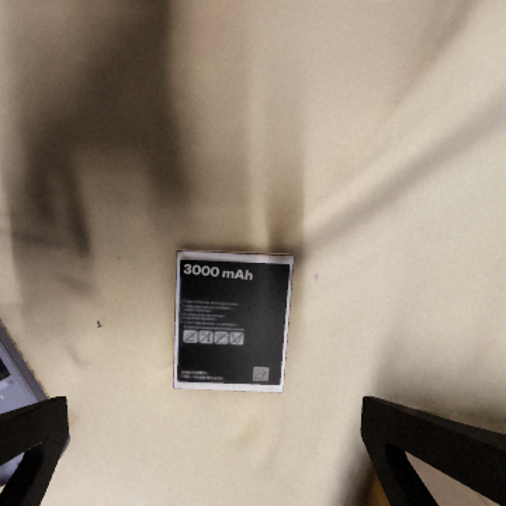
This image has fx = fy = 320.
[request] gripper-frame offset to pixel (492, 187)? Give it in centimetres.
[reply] 15 centimeters right, 8 centimeters up, 7 centimeters forward
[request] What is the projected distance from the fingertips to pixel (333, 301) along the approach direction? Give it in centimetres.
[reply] ~8 centimeters
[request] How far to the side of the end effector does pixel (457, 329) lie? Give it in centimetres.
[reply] 14 centimeters right
